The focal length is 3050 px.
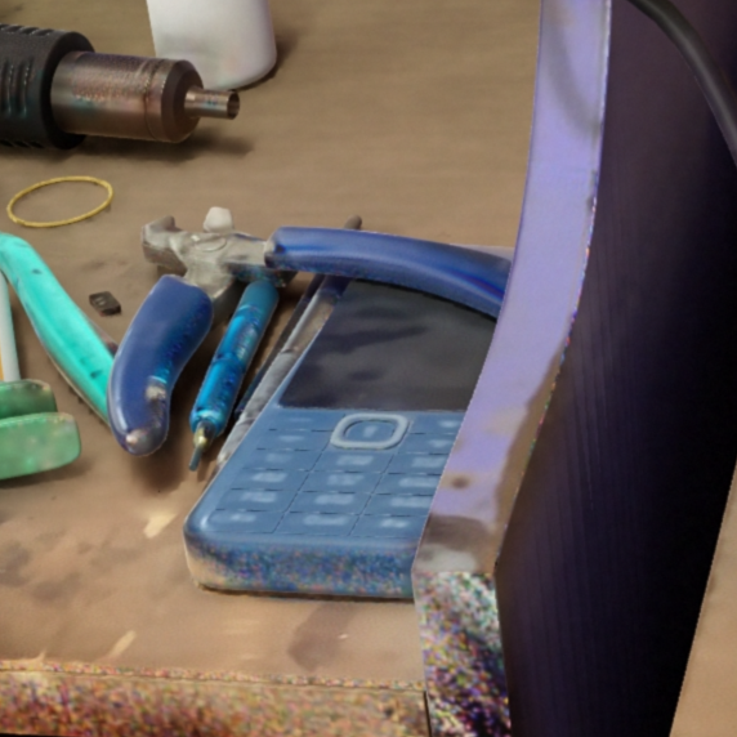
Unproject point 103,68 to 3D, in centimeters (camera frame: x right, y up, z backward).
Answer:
(-7.1, 8.0, -81.5)

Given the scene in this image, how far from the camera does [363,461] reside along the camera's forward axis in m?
0.639

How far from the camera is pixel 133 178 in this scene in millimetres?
815

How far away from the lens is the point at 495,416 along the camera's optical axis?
0.615 metres

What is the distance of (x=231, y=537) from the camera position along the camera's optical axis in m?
0.620

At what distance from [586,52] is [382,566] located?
135mm

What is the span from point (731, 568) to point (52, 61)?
29.1 cm

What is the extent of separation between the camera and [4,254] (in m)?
0.760

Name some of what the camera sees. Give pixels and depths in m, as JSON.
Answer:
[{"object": "blue screwdriver", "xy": [231, 362], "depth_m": 0.698}, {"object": "blue pliers", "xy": [138, 379], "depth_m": 0.674}, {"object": "black hot air gun", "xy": [34, 90], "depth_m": 0.816}]

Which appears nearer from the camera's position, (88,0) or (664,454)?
(664,454)

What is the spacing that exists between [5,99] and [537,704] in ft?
0.935

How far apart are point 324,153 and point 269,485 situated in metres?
0.197

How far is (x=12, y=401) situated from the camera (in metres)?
0.680

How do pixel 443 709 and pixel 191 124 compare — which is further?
pixel 191 124

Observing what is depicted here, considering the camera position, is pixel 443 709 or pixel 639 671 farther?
pixel 639 671

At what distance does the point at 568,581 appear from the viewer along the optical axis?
638 mm

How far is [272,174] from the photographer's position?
0.807 meters

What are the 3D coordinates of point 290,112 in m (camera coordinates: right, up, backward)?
(-0.022, 0.071, -0.841)
